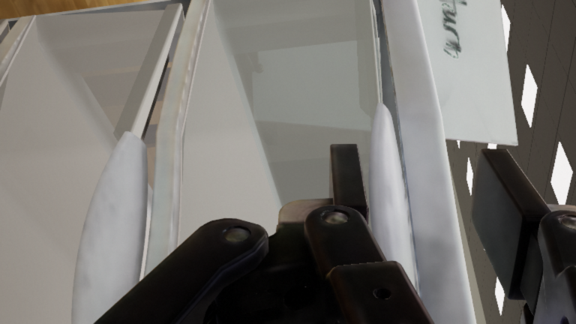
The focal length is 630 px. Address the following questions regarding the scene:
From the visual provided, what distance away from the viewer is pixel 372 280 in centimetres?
9.8

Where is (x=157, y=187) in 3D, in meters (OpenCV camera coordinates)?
(-0.041, 0.008, 0.198)

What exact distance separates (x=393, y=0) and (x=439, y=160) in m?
0.079

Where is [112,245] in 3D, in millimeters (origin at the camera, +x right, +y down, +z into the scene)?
(-50, 24, 181)

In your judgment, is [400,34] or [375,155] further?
[400,34]

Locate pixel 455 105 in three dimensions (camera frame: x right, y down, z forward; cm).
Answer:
(15.5, -5.2, 58.8)

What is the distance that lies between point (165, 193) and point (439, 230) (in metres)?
0.083

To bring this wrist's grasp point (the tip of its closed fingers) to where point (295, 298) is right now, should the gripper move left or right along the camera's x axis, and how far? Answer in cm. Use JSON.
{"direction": "left", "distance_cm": 3.3}

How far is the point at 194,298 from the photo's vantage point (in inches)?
3.99

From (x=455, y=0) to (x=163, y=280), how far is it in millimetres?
570

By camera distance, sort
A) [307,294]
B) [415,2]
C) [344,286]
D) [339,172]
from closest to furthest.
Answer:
1. [344,286]
2. [307,294]
3. [339,172]
4. [415,2]

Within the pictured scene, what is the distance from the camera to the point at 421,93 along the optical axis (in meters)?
0.202

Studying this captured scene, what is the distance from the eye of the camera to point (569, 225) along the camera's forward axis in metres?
0.122

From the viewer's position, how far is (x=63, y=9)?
0.630 m

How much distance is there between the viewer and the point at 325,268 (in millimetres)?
109

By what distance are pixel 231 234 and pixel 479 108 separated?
1.730 feet

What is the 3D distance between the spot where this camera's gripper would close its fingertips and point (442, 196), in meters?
0.020

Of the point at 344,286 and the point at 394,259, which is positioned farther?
the point at 394,259

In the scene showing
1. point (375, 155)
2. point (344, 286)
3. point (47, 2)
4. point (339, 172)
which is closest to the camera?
point (344, 286)

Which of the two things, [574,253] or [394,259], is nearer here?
[574,253]

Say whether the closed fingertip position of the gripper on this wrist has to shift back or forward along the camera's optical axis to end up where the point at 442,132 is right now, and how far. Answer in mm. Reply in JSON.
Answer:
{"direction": "forward", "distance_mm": 26}

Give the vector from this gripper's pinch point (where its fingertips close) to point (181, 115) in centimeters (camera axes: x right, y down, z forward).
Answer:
(-6.9, -2.0, 4.0)

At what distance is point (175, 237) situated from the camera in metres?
0.193

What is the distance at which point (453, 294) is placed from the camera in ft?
0.552

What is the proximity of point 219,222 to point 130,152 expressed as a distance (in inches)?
3.44

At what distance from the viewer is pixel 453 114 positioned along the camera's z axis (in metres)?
0.584
